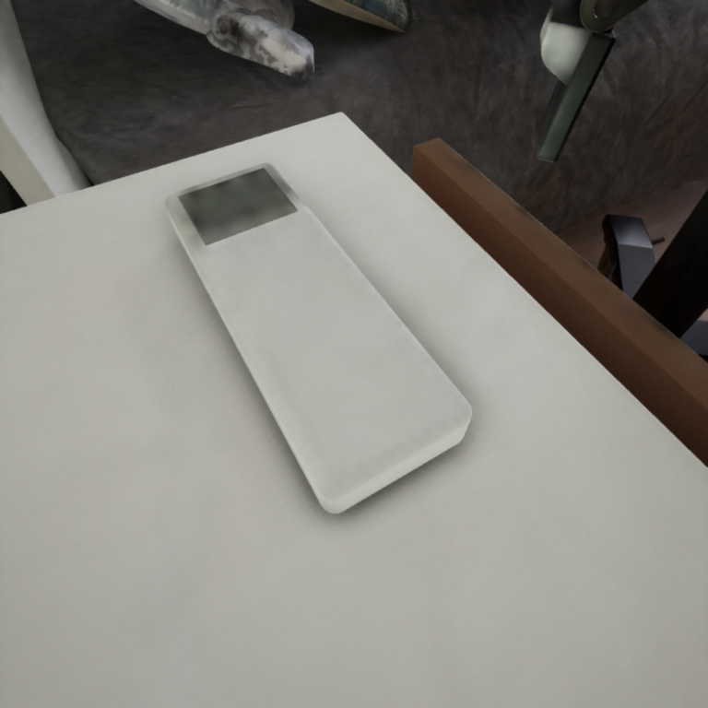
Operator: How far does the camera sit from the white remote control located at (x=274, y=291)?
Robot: It's roughly 12.8 cm from the lens.
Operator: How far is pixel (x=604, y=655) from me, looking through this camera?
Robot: Depth: 9.3 cm.
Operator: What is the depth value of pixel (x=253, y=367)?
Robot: It's 11.6 cm away.
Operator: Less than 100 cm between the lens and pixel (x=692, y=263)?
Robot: Yes.
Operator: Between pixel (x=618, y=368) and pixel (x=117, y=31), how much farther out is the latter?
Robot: Depth difference is 46.7 cm.
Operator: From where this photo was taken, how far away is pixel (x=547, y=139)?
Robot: About 15.3 cm.
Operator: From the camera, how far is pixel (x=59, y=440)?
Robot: The camera is 12.4 cm from pixel (x=59, y=440).
